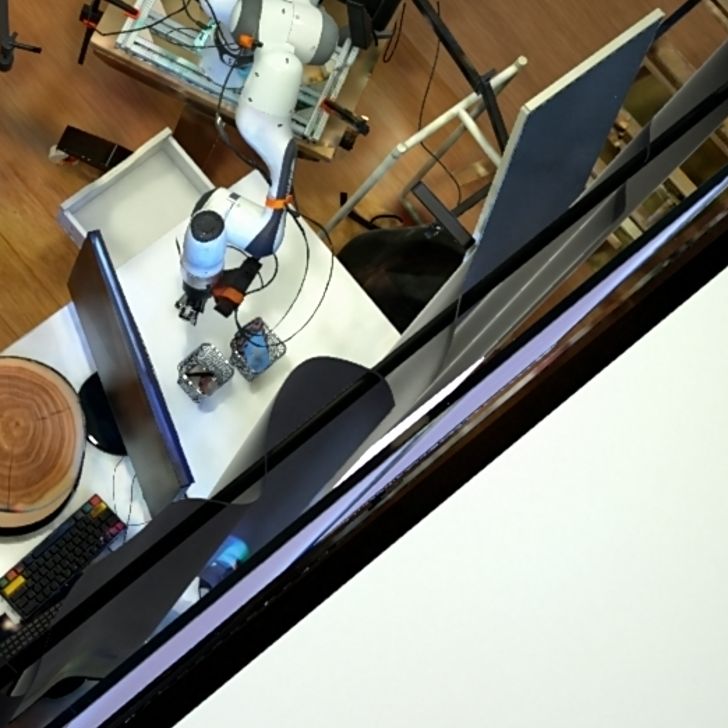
| pixel [239, 208] z distance from camera | 4.36 metres |
| the small keyboard at [52, 576] to the wooden log slice at [20, 446] dist | 0.28 metres |
| real distance the gray pen holder at [193, 392] to the black monitor at [138, 410] | 0.32 metres |
| line length pixel [516, 299] to pixel [4, 552] | 1.50 metres |
| camera-to-pixel [177, 452] distance | 4.27 metres |
| front-most of pixel [407, 106], the small keyboard at [52, 576] | the small keyboard at [52, 576] |
| closer one (pixel [433, 314], the gray pen holder at [193, 392]) | pixel [433, 314] |
